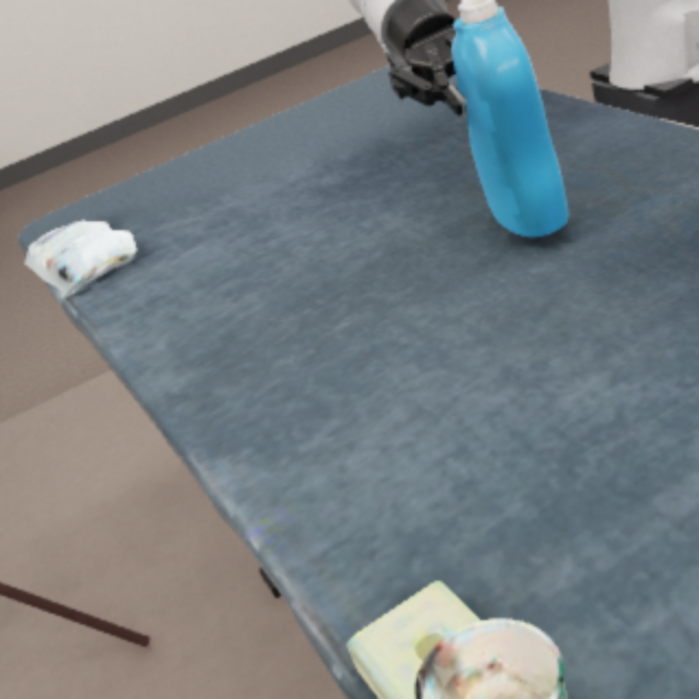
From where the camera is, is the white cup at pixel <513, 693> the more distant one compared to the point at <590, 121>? no
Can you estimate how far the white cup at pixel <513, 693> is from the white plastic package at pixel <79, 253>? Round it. 1.01m
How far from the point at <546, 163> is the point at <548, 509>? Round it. 0.44m
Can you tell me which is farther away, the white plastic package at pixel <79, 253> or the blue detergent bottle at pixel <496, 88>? the white plastic package
